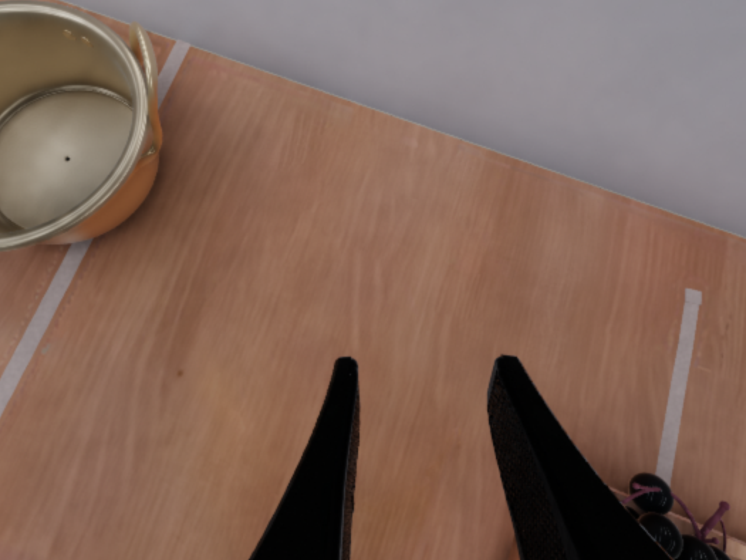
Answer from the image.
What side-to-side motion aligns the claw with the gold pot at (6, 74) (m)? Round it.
0.28 m to the left
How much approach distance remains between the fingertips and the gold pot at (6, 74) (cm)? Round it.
24 cm
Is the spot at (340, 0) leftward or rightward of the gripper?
left
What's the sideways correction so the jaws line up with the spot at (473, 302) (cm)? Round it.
6 cm to the right
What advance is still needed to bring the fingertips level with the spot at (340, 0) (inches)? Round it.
9 in
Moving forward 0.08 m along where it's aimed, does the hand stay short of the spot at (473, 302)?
yes
